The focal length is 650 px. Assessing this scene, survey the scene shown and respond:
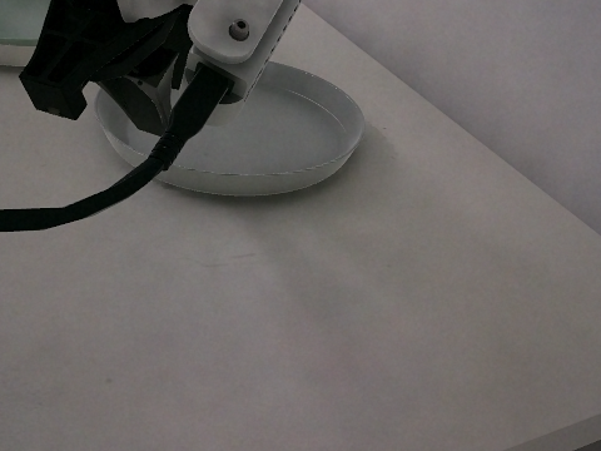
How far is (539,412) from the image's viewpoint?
0.947 feet

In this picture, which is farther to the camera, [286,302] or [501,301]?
[501,301]

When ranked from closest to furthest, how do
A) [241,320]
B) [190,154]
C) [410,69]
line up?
1. [241,320]
2. [190,154]
3. [410,69]

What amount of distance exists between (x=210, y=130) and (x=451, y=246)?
18.4 centimetres

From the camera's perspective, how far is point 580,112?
417 millimetres

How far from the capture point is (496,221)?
0.414m

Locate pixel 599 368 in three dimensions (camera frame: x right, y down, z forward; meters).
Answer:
(0.145, 0.070, 0.316)

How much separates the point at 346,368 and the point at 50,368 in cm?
12.8

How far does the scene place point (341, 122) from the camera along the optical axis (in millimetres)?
485

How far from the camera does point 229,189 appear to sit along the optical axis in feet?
1.270

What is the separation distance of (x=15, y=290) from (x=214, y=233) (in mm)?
107

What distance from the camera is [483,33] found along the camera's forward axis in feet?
1.591

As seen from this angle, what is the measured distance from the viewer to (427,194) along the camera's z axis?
1.409 feet

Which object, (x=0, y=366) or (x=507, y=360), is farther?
(x=507, y=360)

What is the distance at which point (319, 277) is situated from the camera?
1.137 feet

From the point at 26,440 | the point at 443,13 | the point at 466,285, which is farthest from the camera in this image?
the point at 443,13

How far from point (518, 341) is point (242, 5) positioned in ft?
0.694

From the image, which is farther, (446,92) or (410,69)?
(410,69)

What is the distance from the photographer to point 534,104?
45.1 centimetres

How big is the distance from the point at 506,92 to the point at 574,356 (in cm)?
22.2

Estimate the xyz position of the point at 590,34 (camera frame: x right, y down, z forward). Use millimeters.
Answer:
(178, -118, 401)

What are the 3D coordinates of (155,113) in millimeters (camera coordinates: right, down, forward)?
(-74, -57, 334)

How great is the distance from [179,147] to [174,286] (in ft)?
0.457
